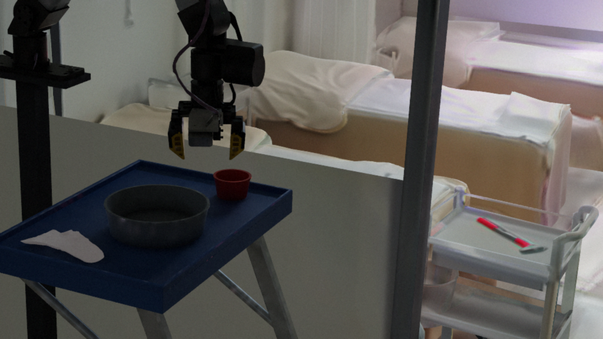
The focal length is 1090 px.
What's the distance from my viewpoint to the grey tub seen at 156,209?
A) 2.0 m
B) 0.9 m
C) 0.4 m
A
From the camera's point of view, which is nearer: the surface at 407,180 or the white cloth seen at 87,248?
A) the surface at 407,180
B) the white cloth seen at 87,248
B
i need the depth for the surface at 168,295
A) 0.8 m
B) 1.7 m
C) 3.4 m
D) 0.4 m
B
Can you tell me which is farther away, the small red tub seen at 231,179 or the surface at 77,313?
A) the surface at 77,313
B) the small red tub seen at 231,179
A
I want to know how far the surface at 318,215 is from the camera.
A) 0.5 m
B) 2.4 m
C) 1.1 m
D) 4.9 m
B
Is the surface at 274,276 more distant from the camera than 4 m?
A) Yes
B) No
B
